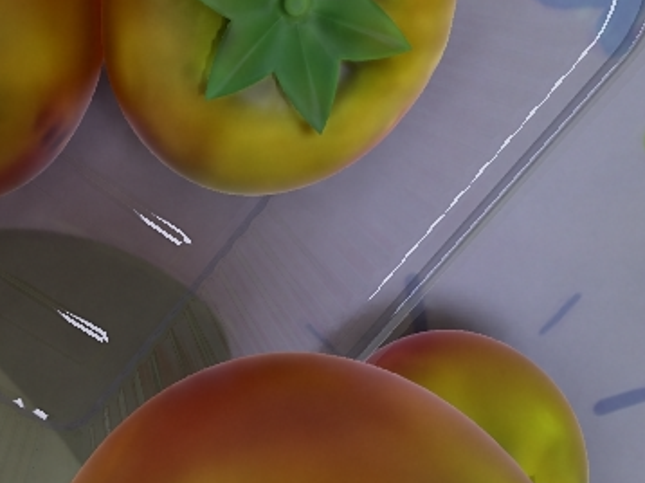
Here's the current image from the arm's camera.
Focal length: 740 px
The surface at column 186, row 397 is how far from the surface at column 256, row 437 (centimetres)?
1.4 cm
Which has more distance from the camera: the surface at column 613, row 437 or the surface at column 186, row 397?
the surface at column 613, row 437
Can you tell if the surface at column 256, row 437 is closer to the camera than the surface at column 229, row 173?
yes
